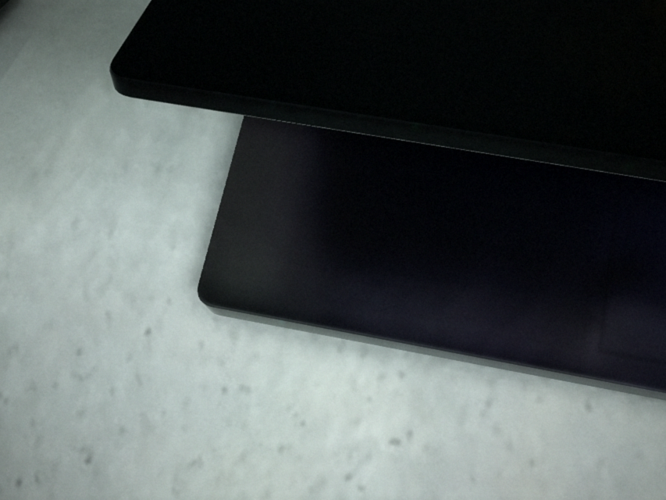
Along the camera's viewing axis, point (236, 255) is 9.4 in out.
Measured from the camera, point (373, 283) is 9.1 in away.
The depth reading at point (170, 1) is 6.6 in.
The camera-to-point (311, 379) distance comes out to 9.5 in.
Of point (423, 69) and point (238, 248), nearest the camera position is point (423, 69).
